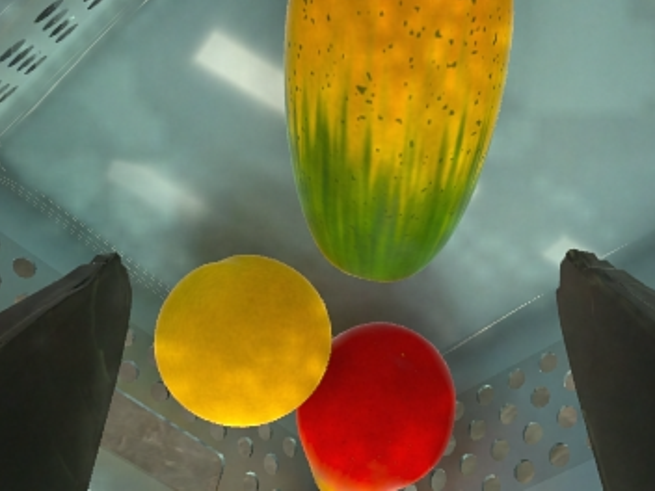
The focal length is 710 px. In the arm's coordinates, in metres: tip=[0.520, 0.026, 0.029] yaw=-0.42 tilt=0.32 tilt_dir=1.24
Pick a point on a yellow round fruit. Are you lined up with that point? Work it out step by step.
Yellow round fruit: pixel (240, 311)
Spot straight below the gripper: (344, 140)
Offset right in the picture ≈ -0.035 m
Offset up in the picture ≈ -0.069 m
Picture right, in the arm's axes = (cos(yaw), sin(yaw)) = (cos(-0.42), sin(-0.42)) = (0.913, -0.408)
Picture up, in the arm's axes = (-sin(yaw), cos(yaw)) = (0.408, 0.913)
Move = offset right × picture right + offset up × picture up = -0.035 × (0.913, -0.408) + (-0.069) × (0.408, 0.913) = (-0.060, -0.049) m
Goal = tip + move = (0.520, 0.026) + (-0.060, -0.049) = (0.460, -0.023) m
Length of the move = √((-0.060)² + (-0.049)²) = 0.077 m
Lined up (within 0.02 m)? 0.077 ≥ 0.02, so no
